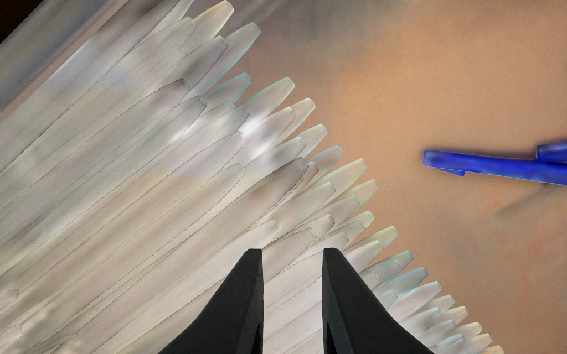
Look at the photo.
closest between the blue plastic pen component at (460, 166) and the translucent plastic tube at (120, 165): the translucent plastic tube
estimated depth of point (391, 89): 17 cm
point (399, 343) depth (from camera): 7 cm
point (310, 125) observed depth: 17 cm
